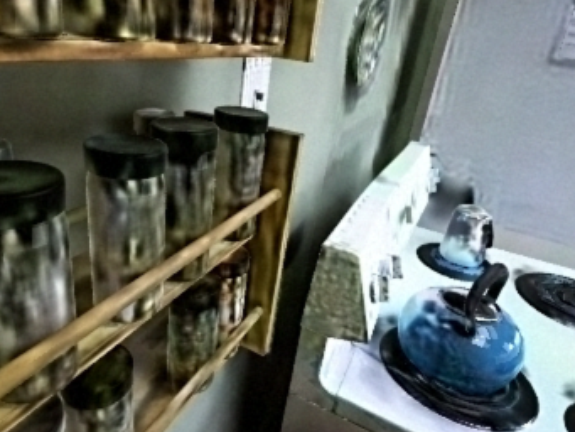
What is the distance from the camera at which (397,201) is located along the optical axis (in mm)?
803

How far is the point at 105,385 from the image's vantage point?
0.223 m

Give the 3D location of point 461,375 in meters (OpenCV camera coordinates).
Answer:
(0.256, 0.241, 0.654)

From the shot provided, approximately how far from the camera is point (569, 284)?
1.080 m

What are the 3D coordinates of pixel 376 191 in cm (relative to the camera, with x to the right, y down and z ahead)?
(15.7, -4.5, 77.3)

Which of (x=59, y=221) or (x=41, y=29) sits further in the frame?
(x=59, y=221)

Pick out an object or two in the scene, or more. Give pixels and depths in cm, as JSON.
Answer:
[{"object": "blue kettle", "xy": [461, 338], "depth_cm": 65.1}, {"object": "spice rack jar", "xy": [21, 299], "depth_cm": 15.2}]

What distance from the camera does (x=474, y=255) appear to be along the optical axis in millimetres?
1061

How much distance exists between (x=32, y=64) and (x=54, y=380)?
0.169 metres

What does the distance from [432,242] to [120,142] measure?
3.652 feet

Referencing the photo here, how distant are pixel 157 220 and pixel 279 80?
378 mm

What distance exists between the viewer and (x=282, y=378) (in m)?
1.124

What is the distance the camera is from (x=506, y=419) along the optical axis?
0.657 meters

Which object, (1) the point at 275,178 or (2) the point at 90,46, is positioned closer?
(2) the point at 90,46

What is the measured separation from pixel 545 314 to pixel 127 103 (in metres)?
0.984

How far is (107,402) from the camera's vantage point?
22.4 centimetres

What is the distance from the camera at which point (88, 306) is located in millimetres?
241

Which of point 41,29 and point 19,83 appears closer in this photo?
point 41,29
